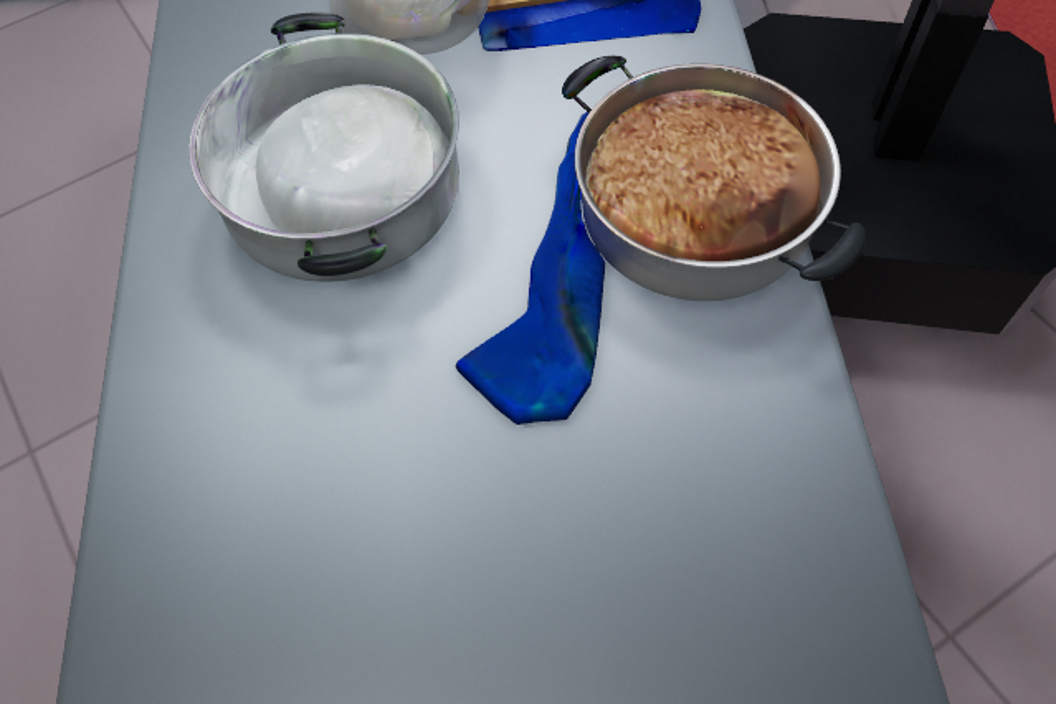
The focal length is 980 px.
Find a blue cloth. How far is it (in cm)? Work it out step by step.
Location: (575, 20)
Edges: (481, 37), (700, 6)
Span in the image = √((700 - 481)² + (37 - 6)²) = 221 px
Actual span ≈ 29.7 cm
Distance from the camera = focal length · actual span / span in the image = 980 · 29.7 / 221 = 131.7 cm
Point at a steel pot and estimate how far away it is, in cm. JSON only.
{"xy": [759, 276], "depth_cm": 104.0}
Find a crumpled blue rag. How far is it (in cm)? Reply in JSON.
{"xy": [513, 371], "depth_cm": 102.7}
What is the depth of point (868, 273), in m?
1.774
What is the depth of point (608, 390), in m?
1.026
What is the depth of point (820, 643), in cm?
88.4
